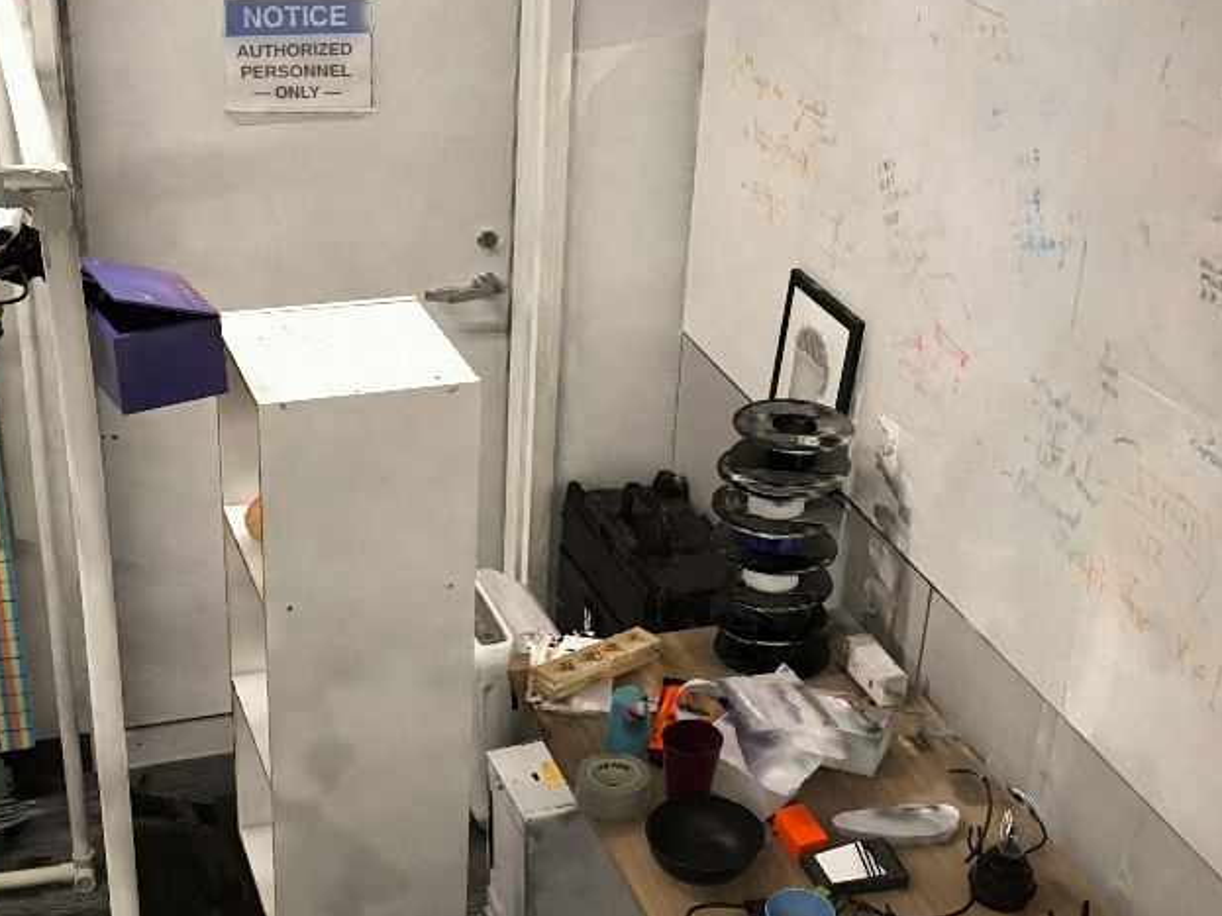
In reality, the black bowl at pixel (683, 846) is 0.17 m wide.
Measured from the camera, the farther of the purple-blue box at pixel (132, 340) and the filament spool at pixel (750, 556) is the filament spool.
